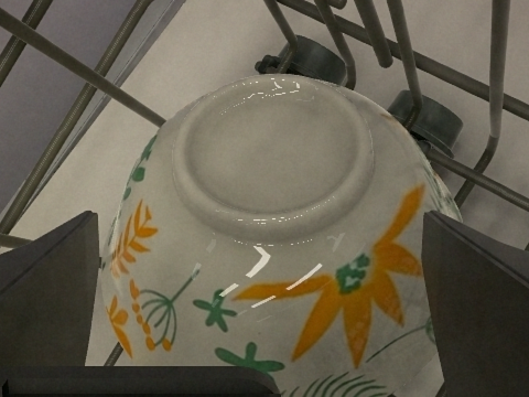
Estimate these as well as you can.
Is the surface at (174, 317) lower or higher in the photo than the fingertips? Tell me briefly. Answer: The surface at (174, 317) is lower in the photo.
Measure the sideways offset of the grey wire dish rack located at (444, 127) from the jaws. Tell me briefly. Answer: About 7.3 cm right, I think.
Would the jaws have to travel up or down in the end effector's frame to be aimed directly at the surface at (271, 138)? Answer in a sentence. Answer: It's up in the gripper's frame.
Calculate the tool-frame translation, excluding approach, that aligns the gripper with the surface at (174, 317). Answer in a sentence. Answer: Translate 2.3 cm left and 3.2 cm down.
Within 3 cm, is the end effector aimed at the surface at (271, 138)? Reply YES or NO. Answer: YES.
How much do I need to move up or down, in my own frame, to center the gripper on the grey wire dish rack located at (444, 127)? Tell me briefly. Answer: Looks like 1.2 cm up.
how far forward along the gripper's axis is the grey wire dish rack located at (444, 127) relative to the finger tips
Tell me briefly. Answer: Around 11.7 cm forward.
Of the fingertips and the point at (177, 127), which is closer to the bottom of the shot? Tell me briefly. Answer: The fingertips are closer to the bottom edge than the point at (177, 127).
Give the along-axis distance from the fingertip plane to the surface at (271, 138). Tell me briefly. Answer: Roughly 5.2 cm ahead of the tips.
